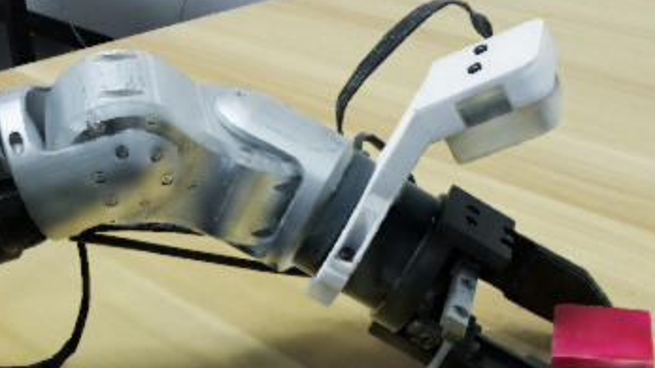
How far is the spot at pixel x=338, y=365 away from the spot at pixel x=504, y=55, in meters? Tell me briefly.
Around 0.17 m, point to point.
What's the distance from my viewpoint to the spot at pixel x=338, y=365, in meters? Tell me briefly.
The spot at pixel x=338, y=365 sits about 0.47 m away.
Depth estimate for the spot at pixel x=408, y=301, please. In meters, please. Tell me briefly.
0.40 m, roughly.
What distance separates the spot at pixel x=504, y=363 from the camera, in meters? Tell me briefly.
0.38 m from the camera.
